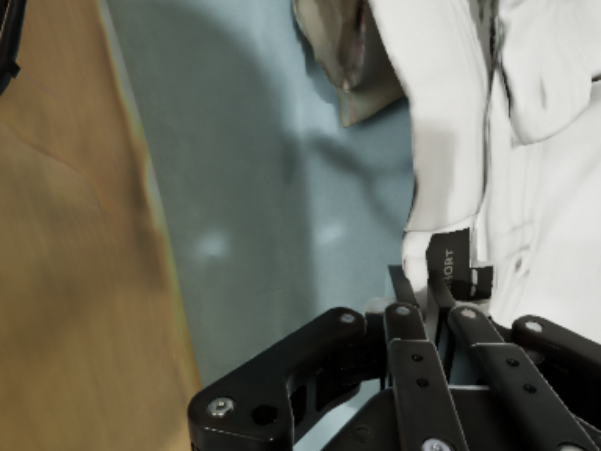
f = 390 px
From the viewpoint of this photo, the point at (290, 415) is 3 inches away.
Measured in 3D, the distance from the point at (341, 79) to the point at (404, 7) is 2 inches.
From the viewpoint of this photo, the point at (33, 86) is 7 inches away.
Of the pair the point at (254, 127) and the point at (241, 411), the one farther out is the point at (254, 127).
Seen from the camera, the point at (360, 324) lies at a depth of 4 inches.
